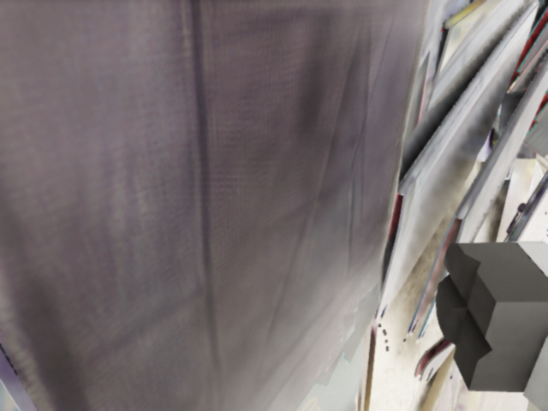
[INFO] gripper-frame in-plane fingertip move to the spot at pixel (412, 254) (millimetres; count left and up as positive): [-102, -127]
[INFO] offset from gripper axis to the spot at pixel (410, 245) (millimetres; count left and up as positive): [-92, -105]
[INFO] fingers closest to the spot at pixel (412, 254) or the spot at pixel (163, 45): spot at pixel (163, 45)
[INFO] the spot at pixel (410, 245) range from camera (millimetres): 273
